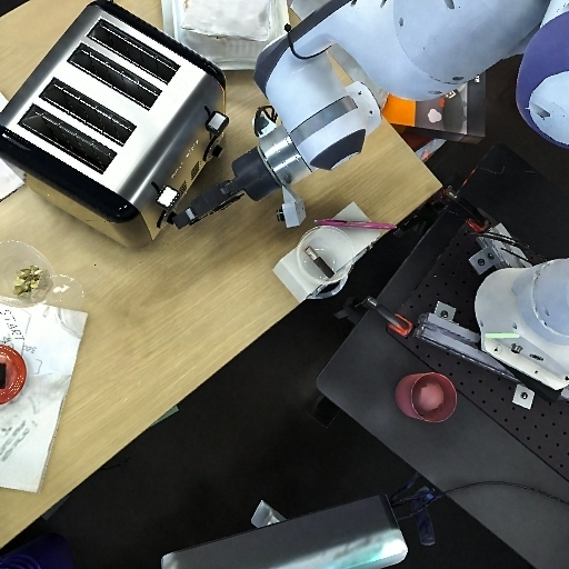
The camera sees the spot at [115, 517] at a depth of 1.489 m.
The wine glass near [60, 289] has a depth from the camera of 0.850 m.
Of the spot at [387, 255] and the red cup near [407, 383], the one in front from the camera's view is the red cup near [407, 383].
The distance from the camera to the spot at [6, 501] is 0.794 m.
